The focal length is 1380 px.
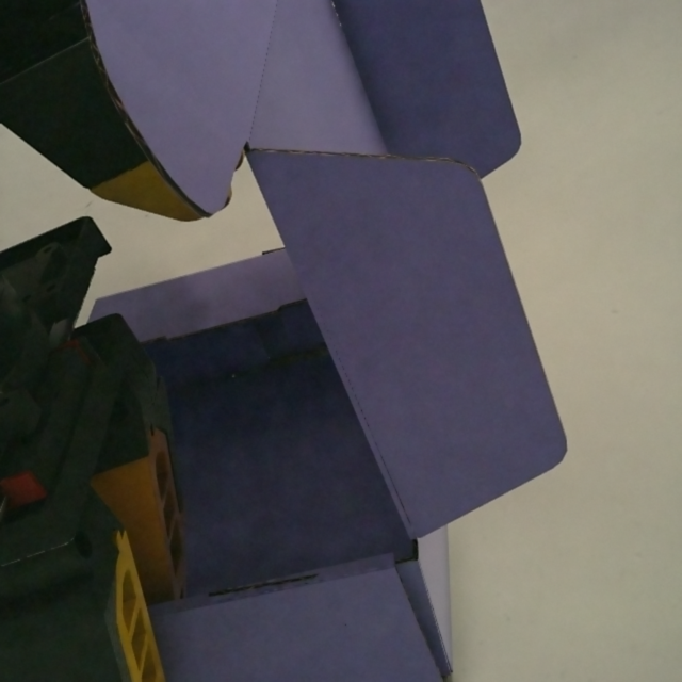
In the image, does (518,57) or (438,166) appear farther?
(518,57)

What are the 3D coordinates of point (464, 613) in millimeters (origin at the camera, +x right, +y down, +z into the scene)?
(30, 67, 339)

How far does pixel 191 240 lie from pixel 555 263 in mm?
162

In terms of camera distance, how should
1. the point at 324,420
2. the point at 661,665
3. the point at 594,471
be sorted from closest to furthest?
the point at 661,665 → the point at 594,471 → the point at 324,420

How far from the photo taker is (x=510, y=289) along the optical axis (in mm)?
262

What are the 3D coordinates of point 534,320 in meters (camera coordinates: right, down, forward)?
(0.060, -0.006, 0.427)

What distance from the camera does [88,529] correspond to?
0.882 ft

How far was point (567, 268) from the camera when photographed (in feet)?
1.46

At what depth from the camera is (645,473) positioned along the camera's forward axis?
1.172 ft

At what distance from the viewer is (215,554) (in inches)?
15.07

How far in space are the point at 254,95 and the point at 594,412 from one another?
0.534 feet

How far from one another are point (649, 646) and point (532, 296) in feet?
0.49

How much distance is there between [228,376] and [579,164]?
0.15 m

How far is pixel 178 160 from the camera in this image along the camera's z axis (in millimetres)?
219

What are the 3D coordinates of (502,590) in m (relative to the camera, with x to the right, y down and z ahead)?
(0.040, 0.062, 0.341)

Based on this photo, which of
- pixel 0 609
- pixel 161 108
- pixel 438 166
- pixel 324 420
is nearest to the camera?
pixel 161 108

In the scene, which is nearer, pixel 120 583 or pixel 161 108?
pixel 161 108

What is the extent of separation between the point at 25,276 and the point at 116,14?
3.81 inches

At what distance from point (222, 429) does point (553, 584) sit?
133 mm

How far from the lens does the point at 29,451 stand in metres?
0.25

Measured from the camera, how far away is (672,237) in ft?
1.44

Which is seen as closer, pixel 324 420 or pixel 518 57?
pixel 324 420

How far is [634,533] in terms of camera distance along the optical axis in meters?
0.34
